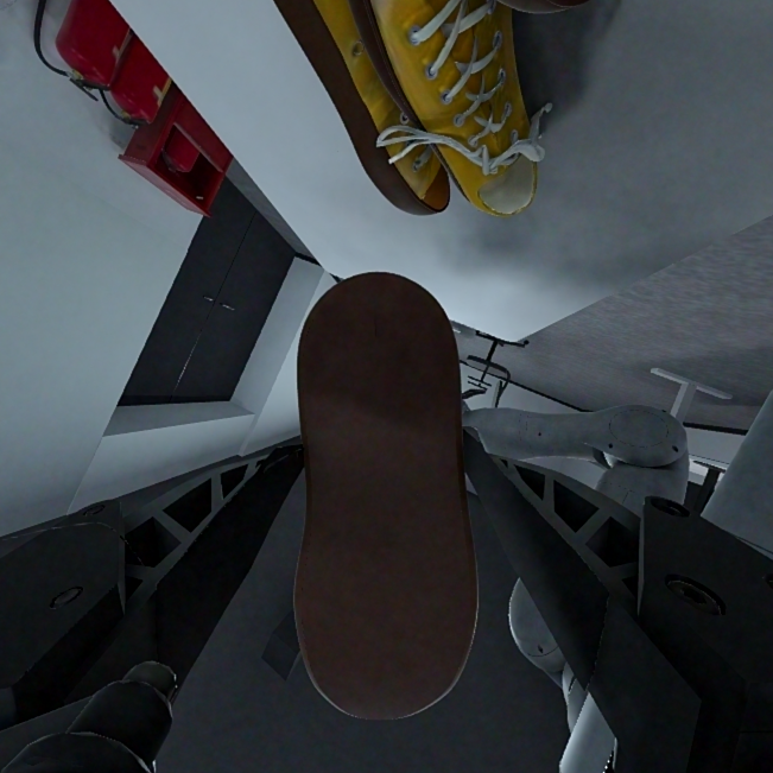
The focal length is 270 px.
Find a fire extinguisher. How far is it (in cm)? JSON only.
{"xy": [100, 25], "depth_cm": 99.3}
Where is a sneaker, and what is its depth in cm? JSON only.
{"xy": [414, 597], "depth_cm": 12.0}
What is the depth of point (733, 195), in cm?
22.9
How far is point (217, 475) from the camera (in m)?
0.081
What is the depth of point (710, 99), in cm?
18.1
